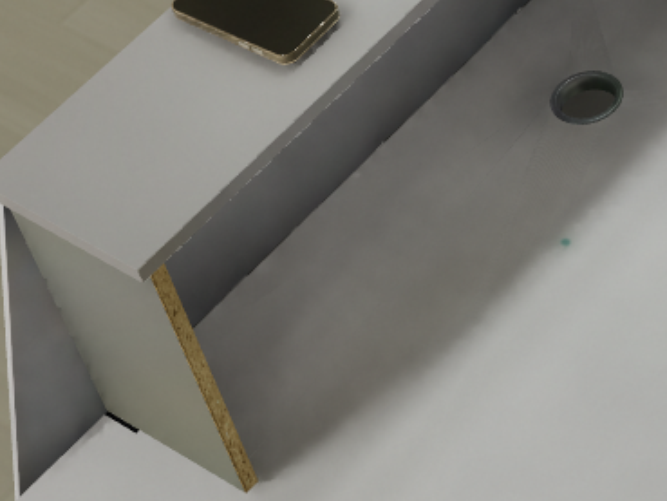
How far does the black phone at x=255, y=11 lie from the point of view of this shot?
8.3 ft
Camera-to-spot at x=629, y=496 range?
8.2 ft
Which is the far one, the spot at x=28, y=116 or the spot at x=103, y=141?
the spot at x=28, y=116
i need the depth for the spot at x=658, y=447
8.3 ft
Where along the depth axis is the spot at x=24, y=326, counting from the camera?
8.5 ft
